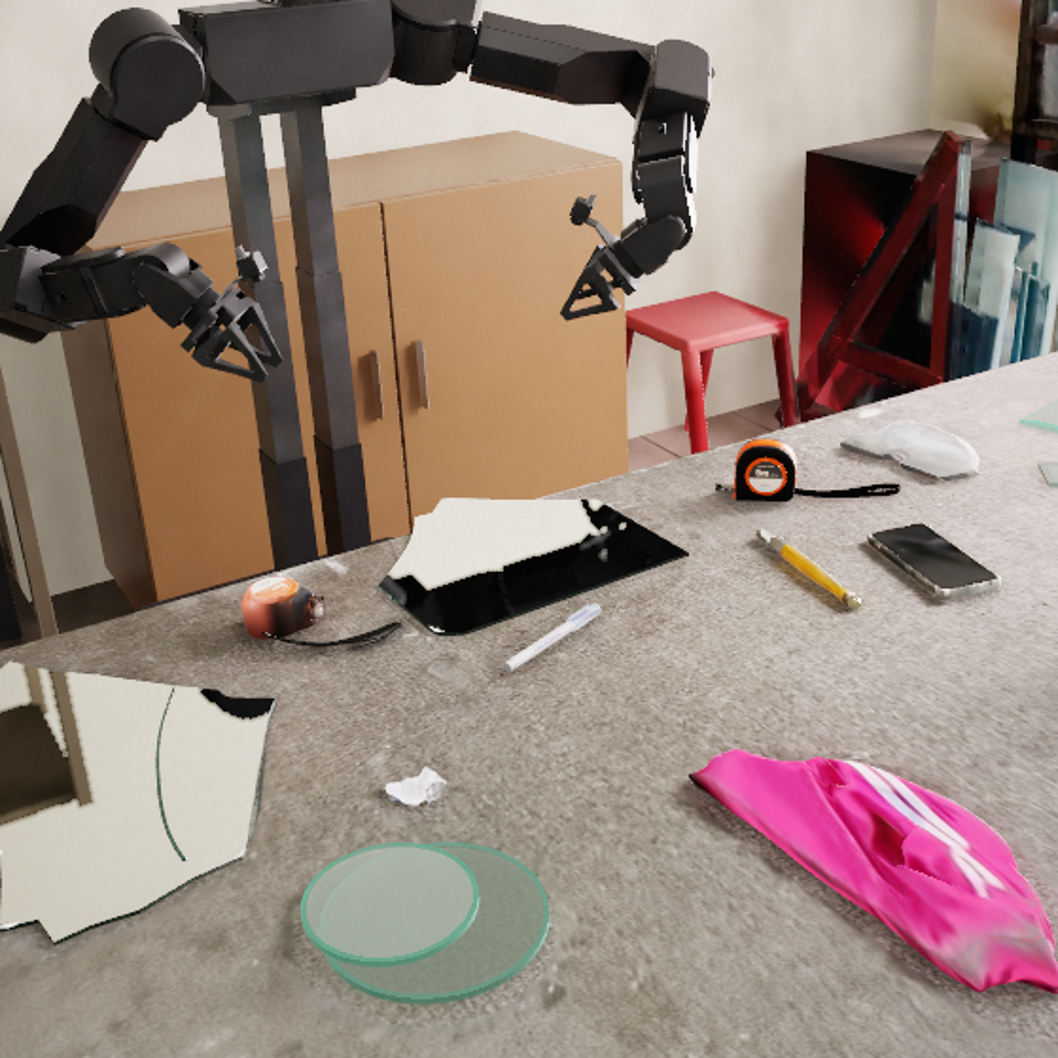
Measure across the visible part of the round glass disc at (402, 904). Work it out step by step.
Actual span ~ 13.0 cm
Edge pixels: (300, 904), (478, 904)
Span in the image = 478 - 300 = 178 px
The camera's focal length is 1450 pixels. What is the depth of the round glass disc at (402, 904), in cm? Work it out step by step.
Distance = focal length * actual span / span in the image = 1450 * 13.0 / 178 = 105.9 cm
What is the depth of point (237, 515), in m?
2.83
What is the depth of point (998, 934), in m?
0.97
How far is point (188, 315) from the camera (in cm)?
175.7
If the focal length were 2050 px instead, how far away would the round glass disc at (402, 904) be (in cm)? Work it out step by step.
Distance = focal length * actual span / span in the image = 2050 * 13.0 / 178 = 149.7 cm
